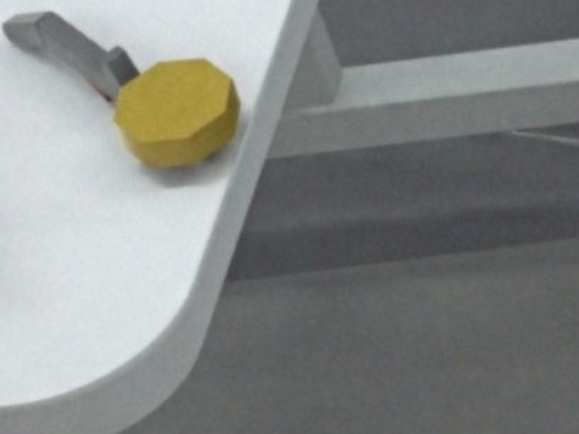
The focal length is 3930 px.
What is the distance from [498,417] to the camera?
2.090 meters

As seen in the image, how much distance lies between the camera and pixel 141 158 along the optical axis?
935 mm

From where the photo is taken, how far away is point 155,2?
3.285 ft

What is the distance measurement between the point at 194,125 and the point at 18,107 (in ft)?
0.235

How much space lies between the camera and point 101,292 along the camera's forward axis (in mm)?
912

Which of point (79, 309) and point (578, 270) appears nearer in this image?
point (79, 309)

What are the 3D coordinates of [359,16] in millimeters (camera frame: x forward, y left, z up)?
(2424, -43, 124)

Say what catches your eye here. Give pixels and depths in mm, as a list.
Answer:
- yellow octagonal knob [196,91]: 937 mm

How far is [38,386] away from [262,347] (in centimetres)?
130.8

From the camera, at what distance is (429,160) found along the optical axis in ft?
7.501

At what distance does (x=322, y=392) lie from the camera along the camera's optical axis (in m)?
2.151

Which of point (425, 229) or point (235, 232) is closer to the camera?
point (235, 232)

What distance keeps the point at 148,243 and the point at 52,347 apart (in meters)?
0.037

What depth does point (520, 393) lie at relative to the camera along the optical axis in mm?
2100

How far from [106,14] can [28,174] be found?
0.064 metres

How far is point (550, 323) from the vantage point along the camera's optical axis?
2.138m

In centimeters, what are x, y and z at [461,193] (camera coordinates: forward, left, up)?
(225.3, -9.9, 1.4)

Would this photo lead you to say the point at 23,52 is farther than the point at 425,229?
No
